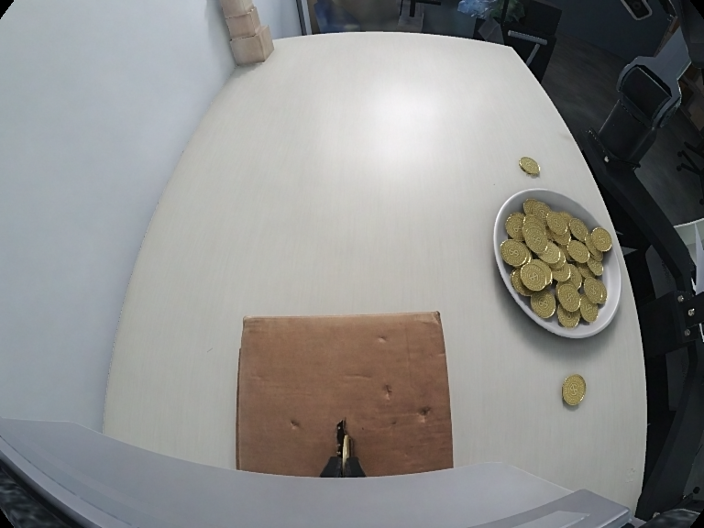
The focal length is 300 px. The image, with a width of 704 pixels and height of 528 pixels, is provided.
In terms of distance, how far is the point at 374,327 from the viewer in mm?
184

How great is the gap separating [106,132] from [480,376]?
51.6 centimetres

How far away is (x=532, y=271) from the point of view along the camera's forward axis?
28.9 centimetres

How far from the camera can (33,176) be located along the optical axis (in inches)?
6.32

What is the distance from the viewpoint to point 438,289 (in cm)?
30.2

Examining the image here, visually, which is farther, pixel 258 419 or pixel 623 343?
pixel 623 343

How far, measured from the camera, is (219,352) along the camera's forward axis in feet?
0.936

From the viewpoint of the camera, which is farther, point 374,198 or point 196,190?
point 196,190

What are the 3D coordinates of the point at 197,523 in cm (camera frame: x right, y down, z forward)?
(-1.1, 1.8, 1.3)

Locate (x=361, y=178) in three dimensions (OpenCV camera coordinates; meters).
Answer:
(0.012, -0.111, 0.371)

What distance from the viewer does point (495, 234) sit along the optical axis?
30.5 centimetres

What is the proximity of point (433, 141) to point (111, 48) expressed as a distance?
47.4 centimetres

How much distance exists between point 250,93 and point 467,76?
43.4 cm

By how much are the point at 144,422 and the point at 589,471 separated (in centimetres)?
51.4

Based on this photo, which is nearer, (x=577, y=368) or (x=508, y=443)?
(x=508, y=443)

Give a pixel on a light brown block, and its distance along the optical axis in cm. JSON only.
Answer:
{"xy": [247, 55], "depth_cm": 53.0}

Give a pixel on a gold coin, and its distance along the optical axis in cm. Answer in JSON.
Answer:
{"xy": [575, 385], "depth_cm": 23.8}

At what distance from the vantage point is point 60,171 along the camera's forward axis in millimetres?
196

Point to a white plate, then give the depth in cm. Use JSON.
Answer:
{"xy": [615, 283], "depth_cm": 27.3}

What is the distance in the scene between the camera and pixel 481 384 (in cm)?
25.6
